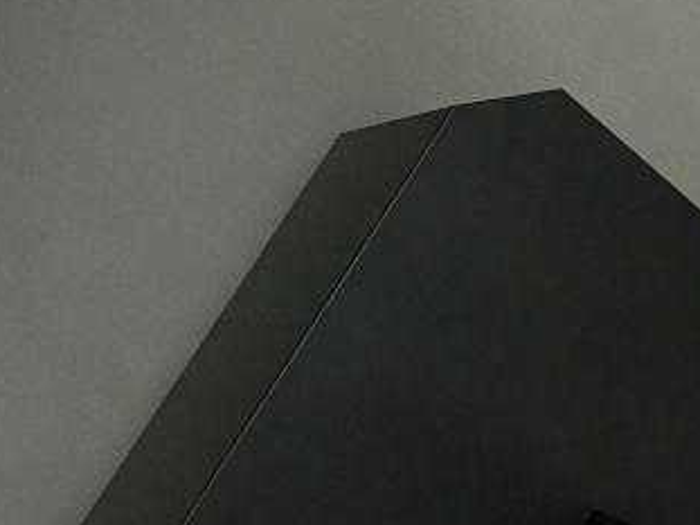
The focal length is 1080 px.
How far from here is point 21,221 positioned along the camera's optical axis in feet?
2.874

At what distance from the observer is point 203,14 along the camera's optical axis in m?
0.931

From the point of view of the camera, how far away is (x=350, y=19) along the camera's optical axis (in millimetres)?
983

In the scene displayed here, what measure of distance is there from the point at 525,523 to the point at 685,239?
0.794ft

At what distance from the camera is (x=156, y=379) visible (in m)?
0.922

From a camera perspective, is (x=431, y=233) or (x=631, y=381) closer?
(x=431, y=233)

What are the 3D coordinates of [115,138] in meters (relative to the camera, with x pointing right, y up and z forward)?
(-0.197, 0.104, 0.905)

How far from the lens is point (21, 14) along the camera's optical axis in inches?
34.39

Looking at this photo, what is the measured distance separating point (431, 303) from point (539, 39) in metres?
0.404

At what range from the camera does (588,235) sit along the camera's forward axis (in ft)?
2.624

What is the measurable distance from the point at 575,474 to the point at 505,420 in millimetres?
72

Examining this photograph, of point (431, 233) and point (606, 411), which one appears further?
point (606, 411)

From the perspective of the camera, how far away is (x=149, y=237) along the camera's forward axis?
91.7 centimetres

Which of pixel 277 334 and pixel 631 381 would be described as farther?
pixel 631 381

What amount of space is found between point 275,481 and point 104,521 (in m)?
0.188

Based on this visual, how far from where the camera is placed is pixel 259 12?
0.950 m

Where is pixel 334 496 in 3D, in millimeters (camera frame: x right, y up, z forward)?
(-11, -159, 729)

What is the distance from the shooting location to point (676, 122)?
1117 mm

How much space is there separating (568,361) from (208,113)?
1.214ft

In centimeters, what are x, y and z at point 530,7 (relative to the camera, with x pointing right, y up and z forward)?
(16.8, 23.8, 105.1)

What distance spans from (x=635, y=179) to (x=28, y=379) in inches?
19.84
